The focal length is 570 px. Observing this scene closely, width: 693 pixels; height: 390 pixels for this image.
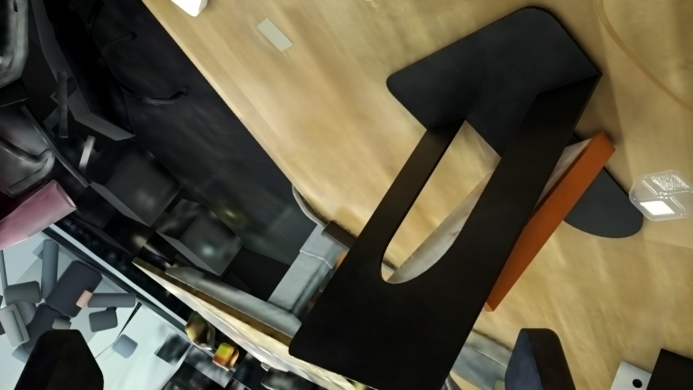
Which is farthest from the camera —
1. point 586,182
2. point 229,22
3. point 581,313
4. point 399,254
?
point 399,254

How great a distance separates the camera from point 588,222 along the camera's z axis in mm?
325

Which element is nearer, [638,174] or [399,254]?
[638,174]

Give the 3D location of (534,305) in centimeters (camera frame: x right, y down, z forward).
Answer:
(15.4, 9.1, 46.7)

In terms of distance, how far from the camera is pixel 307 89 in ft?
1.259

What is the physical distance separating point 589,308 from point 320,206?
0.837ft

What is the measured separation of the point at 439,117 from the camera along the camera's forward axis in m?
0.321

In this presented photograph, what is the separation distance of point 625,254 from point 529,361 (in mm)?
265

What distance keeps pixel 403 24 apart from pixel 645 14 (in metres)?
0.111

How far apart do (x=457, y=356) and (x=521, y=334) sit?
8.1cm

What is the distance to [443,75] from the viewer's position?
0.952 ft

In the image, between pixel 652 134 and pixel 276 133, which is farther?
pixel 276 133

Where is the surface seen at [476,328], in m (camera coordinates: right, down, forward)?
(0.136, 0.140, 0.596)

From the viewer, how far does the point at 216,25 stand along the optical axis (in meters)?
0.380

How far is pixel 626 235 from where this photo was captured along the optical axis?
31.5cm

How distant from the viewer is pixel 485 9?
0.800 ft

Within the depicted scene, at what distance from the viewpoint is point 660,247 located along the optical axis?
1.022 feet

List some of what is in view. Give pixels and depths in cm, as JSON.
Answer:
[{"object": "black bookend", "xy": [527, 50], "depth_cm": 24.6}, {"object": "clear block", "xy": [655, 197], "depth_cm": 25.6}]
